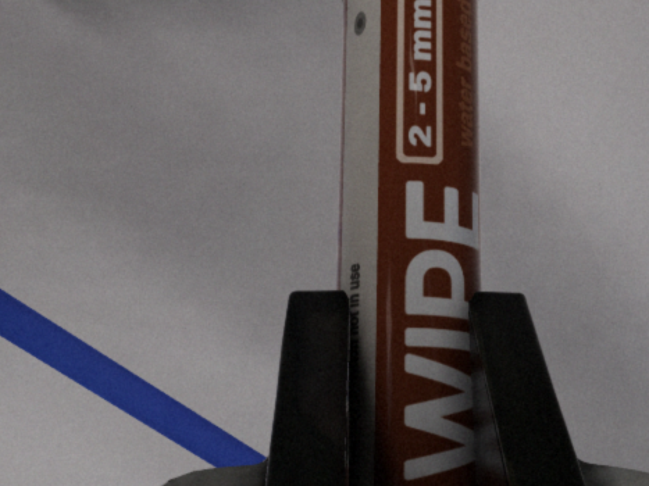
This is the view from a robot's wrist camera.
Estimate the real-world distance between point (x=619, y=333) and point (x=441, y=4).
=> 353 millimeters
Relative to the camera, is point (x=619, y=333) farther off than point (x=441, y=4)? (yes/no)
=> yes
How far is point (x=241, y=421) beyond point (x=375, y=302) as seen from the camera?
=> 365 millimeters
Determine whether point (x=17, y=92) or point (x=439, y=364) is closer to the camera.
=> point (x=439, y=364)
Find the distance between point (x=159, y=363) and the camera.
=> 446 millimeters
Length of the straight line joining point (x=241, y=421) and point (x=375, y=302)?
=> 377 millimeters
